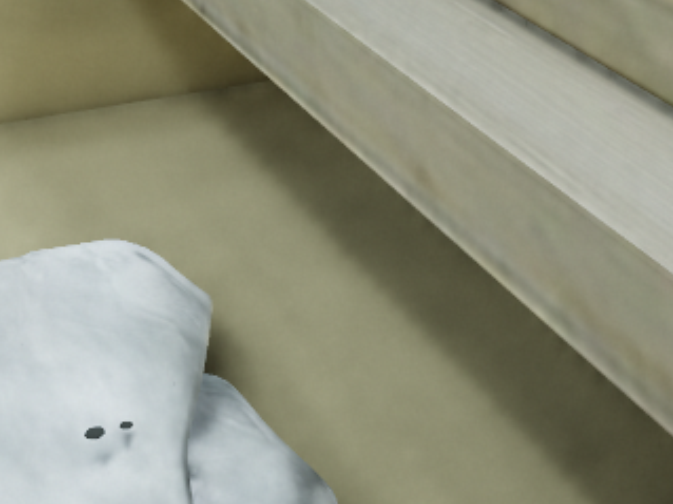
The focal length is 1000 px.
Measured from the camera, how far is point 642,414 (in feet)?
1.486

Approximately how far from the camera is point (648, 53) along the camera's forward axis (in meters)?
0.320

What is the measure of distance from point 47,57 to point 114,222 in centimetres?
12.4

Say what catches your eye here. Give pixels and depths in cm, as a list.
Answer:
- white crumpled cloth (5,448): 30.8 cm

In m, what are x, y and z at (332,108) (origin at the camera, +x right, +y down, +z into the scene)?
(-0.002, -0.050, 0.353)

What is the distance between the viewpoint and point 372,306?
48.6cm

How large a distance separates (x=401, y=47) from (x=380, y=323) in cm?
17.7

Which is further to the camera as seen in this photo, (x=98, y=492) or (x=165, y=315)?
(x=165, y=315)

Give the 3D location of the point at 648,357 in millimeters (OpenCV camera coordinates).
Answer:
(77, 26, 256)

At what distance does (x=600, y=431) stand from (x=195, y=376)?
0.192 metres

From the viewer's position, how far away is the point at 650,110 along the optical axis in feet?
1.037

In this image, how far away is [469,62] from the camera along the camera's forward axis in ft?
1.075

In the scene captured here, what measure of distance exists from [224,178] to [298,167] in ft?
0.152

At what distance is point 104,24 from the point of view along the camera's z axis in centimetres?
57.6

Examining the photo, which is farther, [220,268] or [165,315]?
[220,268]

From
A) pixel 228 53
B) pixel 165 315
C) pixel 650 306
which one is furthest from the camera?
pixel 228 53

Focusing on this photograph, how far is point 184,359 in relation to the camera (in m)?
0.347

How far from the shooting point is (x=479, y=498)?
39.7cm
